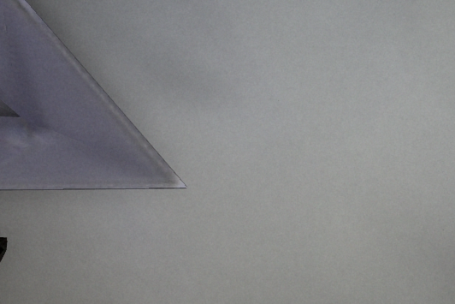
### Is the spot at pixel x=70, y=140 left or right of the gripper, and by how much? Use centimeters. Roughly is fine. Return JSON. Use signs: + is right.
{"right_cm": 2}

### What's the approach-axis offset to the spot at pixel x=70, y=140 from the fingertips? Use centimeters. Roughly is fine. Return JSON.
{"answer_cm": 2}

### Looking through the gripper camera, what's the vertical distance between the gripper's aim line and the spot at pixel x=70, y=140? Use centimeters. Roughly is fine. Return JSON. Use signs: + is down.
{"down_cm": 2}

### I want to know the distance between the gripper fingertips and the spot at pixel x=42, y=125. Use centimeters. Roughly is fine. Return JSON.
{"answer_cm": 3}

